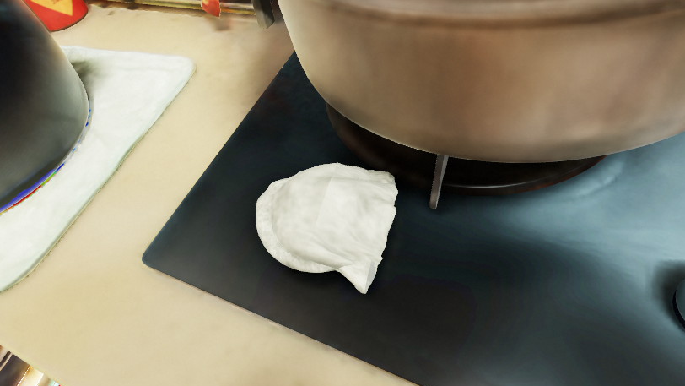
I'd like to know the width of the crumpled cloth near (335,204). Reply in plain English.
Roughly 8.5 centimeters.
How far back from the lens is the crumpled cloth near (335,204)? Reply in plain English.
The camera is 22.2 centimeters from the crumpled cloth near (335,204).
